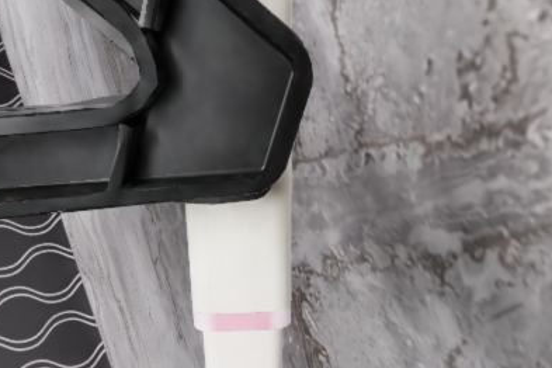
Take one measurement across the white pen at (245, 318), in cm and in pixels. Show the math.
True span ~ 1.1 cm
Opposite edges: (193, 318), (290, 318)
Span in the image = 290 - 193 = 97 px
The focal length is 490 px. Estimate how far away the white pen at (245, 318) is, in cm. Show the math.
Distance = focal length * true span / span in the image = 490 * 1.1 / 97 = 5.6 cm
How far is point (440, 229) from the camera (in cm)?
13.7
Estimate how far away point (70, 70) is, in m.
0.385
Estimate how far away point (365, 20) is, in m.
0.143
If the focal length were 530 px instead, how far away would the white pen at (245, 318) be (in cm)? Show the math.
Distance = focal length * true span / span in the image = 530 * 1.1 / 97 = 6.0 cm
